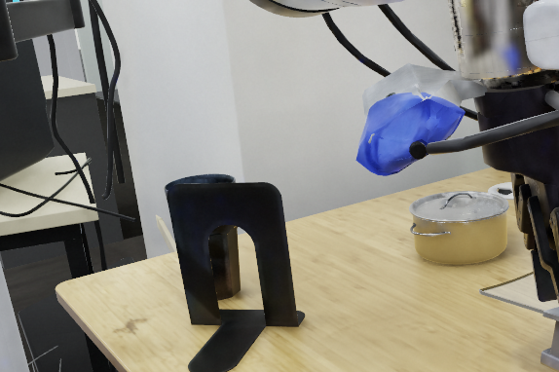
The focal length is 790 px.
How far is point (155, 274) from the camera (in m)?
0.990
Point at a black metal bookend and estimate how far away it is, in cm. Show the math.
Position in the image: (259, 201)
Edge pixels: (226, 183), (247, 350)
Size in pixels = sqrt((247 - 226)^2 + (350 - 183)^2) = 168 px
Physical size: about 16.4 cm
Depth = focal length * physical size / size in pixels = 790 * 16.4 / 168 = 77.1 cm
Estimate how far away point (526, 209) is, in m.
0.492
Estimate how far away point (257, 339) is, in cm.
79.4
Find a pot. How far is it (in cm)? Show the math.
Position in the image: (491, 243)
Edge pixels: (413, 240), (507, 233)
Size in pixels = sqrt((507 - 413)^2 + (240 - 233)^2) = 94 px
Physical size: about 11.3 cm
Depth = focal length * physical size / size in pixels = 790 * 11.3 / 94 = 95.0 cm
